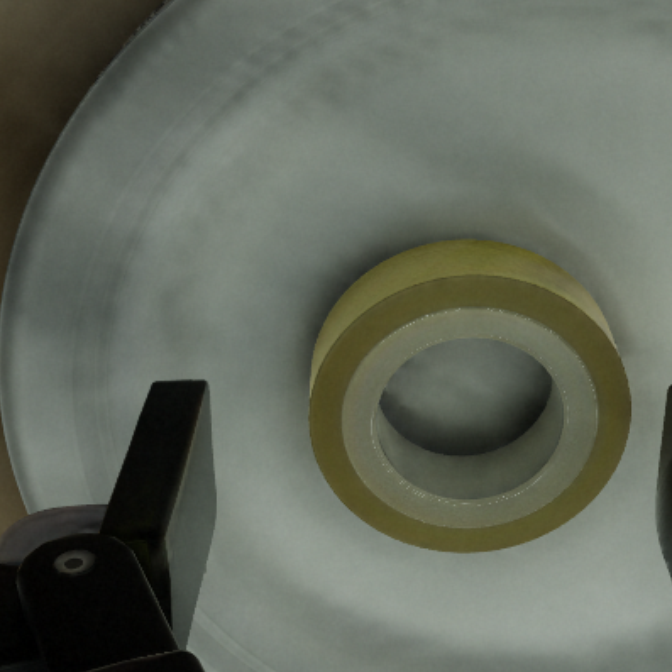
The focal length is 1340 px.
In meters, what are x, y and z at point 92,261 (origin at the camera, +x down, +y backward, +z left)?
(-0.010, -0.179, 0.032)

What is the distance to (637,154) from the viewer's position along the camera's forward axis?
0.185 m

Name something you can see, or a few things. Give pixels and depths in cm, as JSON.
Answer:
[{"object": "yellow tape roll", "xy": [427, 278], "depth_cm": 18.0}]

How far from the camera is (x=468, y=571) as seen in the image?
0.218 m

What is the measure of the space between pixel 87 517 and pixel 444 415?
0.070 meters

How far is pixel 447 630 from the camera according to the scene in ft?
0.737

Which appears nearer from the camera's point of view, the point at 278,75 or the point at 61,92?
the point at 278,75

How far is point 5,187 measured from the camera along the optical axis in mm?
203

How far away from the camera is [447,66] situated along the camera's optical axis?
18.0 cm

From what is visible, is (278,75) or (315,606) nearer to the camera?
(278,75)

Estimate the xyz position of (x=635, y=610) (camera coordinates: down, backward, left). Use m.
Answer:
(0.046, -0.221, -0.050)

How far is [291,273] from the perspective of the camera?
0.195 m

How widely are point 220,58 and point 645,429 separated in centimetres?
8.7

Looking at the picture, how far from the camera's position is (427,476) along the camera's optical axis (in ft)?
0.652

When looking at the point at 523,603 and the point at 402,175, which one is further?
the point at 523,603

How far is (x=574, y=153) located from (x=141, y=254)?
61 millimetres

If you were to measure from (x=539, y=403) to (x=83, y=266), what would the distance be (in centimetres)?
7.1

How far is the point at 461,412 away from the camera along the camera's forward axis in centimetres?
20.4
